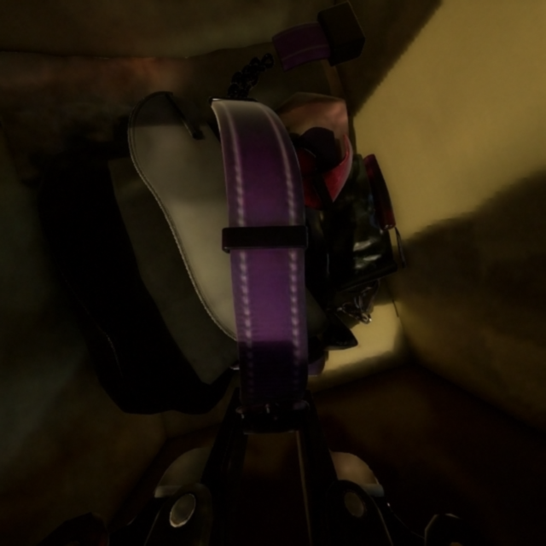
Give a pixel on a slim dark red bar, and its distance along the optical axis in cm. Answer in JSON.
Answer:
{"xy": [383, 194], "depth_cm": 14.1}

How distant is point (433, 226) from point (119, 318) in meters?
0.226

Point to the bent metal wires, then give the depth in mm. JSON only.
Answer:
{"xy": [373, 297], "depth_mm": 157}

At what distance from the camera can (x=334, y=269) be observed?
5.69 inches

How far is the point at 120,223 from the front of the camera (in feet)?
0.371

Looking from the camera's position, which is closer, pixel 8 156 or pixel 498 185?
pixel 498 185

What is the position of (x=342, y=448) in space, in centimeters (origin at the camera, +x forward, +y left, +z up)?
(11.2, -4.9, -12.3)

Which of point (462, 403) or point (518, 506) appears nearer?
point (518, 506)

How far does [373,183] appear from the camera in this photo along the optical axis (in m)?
0.145

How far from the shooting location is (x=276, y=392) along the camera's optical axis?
0.060m

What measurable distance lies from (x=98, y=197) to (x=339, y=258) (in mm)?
187

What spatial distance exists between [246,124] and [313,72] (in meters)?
0.168

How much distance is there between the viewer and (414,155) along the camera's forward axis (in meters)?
0.113

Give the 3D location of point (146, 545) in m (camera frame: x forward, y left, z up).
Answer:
(0.030, 0.024, -0.051)

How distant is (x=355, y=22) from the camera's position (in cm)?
10.1

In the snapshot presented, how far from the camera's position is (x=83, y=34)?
0.120 meters

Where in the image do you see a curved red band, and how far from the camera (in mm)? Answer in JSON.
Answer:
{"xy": [318, 139], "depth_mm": 110}

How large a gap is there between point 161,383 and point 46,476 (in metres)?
0.066

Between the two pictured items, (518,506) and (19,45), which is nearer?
(518,506)

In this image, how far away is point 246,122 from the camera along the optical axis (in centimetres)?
6.3
